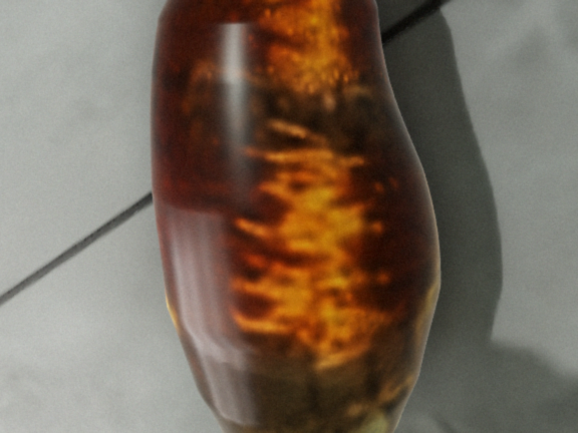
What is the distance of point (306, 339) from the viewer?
0.345ft

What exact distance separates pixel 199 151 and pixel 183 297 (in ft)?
0.073

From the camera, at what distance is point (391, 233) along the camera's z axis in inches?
4.19

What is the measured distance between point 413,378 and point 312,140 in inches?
1.69

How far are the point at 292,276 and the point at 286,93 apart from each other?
0.023 meters

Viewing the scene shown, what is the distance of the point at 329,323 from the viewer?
105 mm

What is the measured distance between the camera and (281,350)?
10.6cm

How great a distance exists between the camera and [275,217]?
0.331ft

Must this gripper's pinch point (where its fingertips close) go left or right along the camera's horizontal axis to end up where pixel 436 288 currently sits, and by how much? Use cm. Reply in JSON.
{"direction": "right", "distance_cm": 2.1}

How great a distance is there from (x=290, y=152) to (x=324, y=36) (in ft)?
0.049

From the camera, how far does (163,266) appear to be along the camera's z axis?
4.63 inches

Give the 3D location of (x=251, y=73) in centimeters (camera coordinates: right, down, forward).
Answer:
(-0.5, -1.8, 9.8)

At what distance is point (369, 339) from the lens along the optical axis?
0.108 metres

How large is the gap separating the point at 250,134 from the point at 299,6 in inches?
0.66

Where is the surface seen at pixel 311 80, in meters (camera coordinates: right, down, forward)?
(0.003, -0.017, 0.099)

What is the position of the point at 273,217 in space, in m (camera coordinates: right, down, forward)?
(-0.002, 0.000, 0.101)

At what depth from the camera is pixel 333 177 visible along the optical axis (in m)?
0.101

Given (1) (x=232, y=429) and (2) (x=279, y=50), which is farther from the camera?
(1) (x=232, y=429)

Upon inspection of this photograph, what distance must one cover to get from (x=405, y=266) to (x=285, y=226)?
19mm

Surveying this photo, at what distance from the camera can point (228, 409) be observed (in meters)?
0.116

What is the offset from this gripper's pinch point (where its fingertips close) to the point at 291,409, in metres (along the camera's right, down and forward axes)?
(0.000, 0.005, 0.014)

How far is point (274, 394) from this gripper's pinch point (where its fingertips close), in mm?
14
